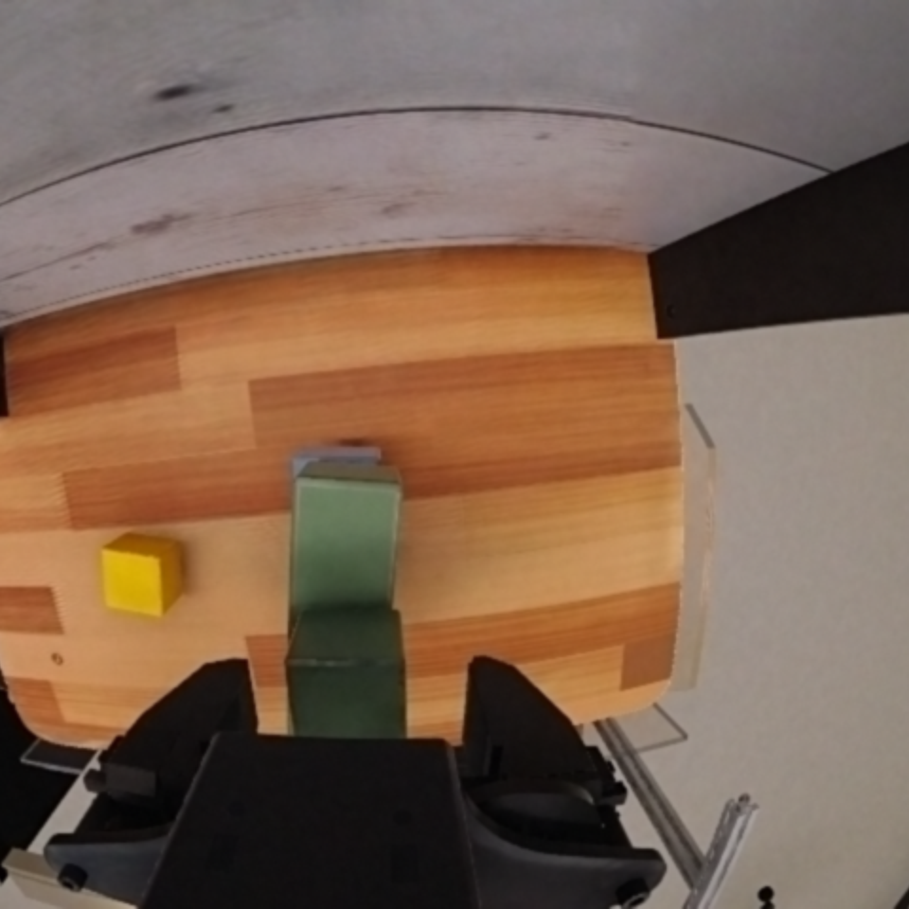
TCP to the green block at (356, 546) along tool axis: 2.3 cm
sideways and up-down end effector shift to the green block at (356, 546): left by 0.1 cm, up by 3.3 cm
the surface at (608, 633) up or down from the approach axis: down
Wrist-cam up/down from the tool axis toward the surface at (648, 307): up
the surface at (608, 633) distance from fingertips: 17.1 cm
